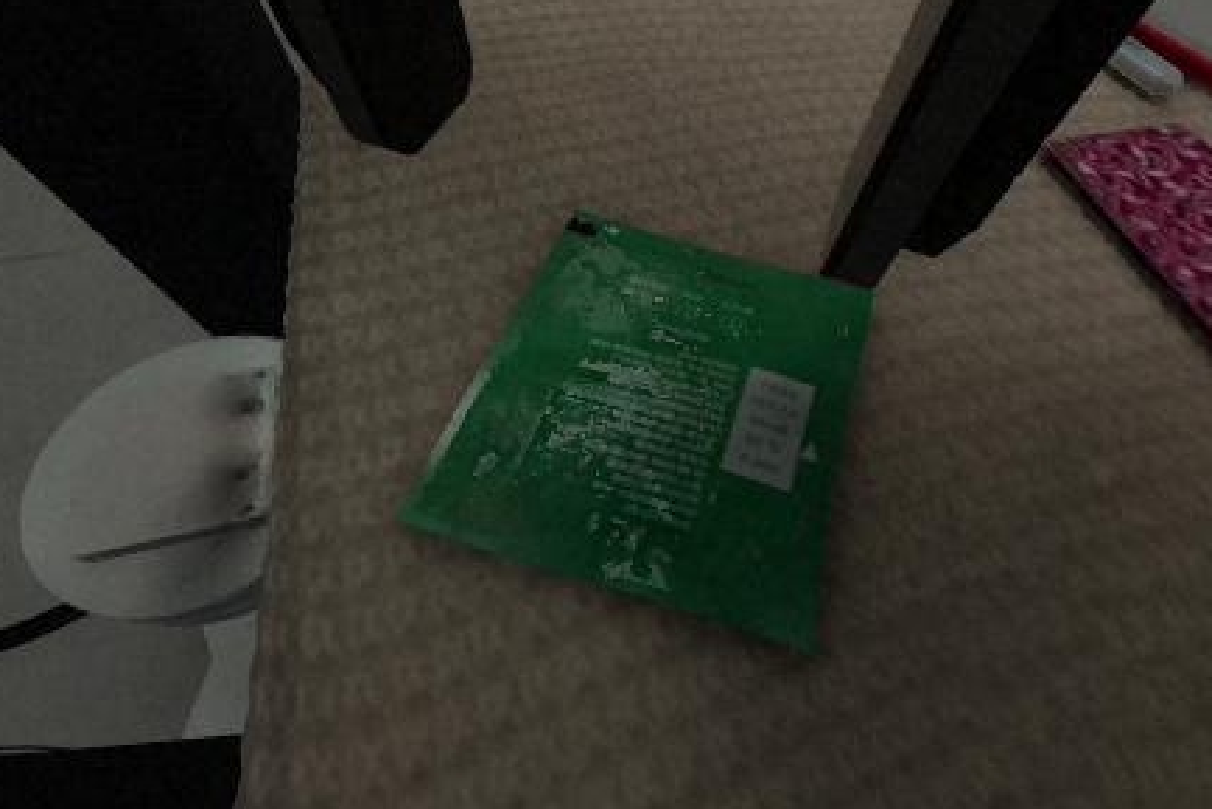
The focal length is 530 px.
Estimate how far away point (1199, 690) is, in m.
0.10
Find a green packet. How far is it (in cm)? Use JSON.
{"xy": [586, 398], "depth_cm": 12.0}
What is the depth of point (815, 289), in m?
0.14
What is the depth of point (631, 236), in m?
0.15
